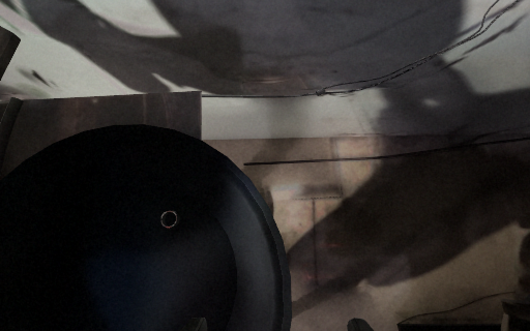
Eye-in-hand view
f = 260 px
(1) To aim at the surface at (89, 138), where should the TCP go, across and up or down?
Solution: 11.5 cm to the left and 4.6 cm up.
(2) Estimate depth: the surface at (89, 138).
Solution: 15.9 cm.
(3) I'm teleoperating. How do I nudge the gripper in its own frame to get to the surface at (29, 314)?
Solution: 15.4 cm to the left, 6.0 cm down and 5.1 cm forward.
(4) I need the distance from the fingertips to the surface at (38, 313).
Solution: 17.2 cm.
